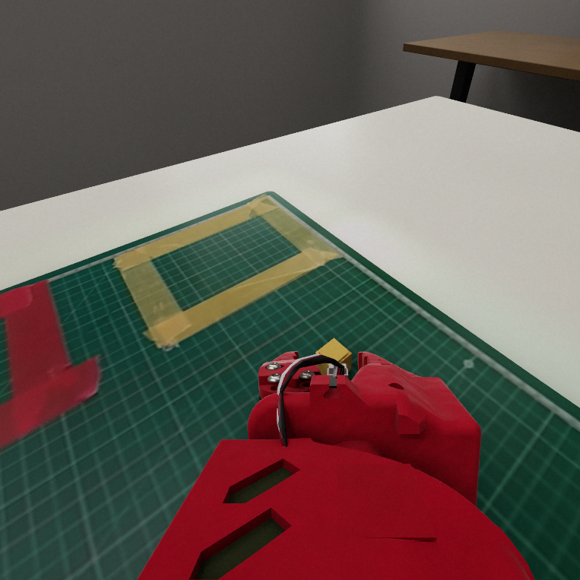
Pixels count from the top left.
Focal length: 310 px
Prompt: which direction should the robot hand go, and how much, to face the spot at pixel (x=56, y=295) straight on
Reply in plain English.
Response: Adjust 220 millimeters left and 27 millimeters up.

Prompt: gripper has to go left to reach the spot at pixel (x=461, y=204)? (yes/no)
Response: No.

Prompt: Given the gripper's current pointing direction, how far ahead of the fingertips is the spot at pixel (x=56, y=295)? Reply in plain English.
Response: 67 millimeters.

Prompt: How far must you still advance to be level with the spot at pixel (x=461, y=204)? Reply in plain English.
Response: Something like 185 millimeters.

Prompt: Should the gripper go up or down in the onboard camera view so it's aimed squarely at the spot at pixel (x=461, y=204)? Reply in plain English.
Response: Up from the camera's view.

